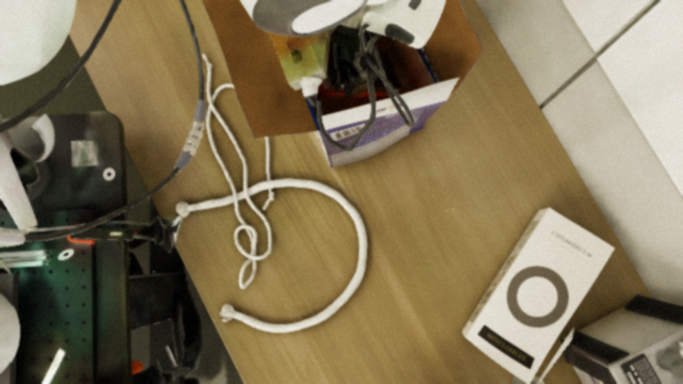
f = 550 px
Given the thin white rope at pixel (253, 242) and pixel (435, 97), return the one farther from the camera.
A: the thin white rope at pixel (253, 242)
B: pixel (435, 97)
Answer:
A
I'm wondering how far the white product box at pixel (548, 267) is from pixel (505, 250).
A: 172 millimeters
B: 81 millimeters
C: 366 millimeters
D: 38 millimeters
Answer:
B
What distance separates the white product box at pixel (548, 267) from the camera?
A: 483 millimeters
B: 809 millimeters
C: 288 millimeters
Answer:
B
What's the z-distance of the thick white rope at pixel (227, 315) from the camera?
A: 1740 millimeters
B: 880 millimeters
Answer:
B
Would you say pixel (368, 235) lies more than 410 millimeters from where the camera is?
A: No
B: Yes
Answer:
B
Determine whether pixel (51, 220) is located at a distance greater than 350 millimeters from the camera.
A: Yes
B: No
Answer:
A
